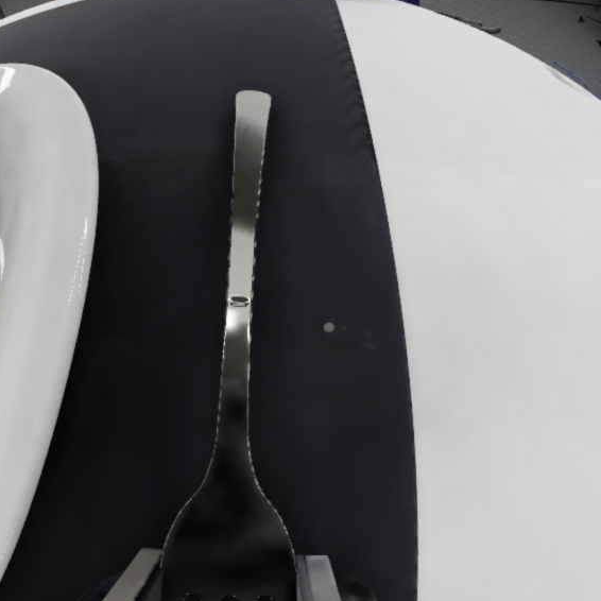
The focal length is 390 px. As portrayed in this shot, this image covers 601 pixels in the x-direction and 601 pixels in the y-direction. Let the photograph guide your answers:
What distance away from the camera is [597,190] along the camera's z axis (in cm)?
13.1

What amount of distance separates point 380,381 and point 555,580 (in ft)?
0.265

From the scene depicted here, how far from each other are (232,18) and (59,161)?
0.129 m

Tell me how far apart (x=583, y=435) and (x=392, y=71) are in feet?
0.511

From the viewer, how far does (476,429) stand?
0.092 metres

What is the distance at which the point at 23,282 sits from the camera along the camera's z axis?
8.1cm

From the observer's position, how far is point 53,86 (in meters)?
0.101

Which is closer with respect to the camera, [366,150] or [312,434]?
[312,434]

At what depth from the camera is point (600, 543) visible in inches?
3.08

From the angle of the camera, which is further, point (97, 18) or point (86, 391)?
point (97, 18)

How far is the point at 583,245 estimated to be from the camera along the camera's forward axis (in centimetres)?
11.8

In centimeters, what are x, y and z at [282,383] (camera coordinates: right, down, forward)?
(-0.4, 2.0, 9.3)

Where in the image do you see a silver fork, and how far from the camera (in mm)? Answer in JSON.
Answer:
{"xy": [227, 535], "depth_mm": 62}

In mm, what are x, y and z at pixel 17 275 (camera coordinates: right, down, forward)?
(-73, -7, 84)

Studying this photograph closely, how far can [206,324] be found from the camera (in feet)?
0.320

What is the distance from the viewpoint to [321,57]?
147 millimetres

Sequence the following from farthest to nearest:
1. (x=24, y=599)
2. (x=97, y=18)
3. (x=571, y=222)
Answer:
(x=97, y=18), (x=571, y=222), (x=24, y=599)

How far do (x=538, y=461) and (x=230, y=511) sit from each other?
0.083 meters
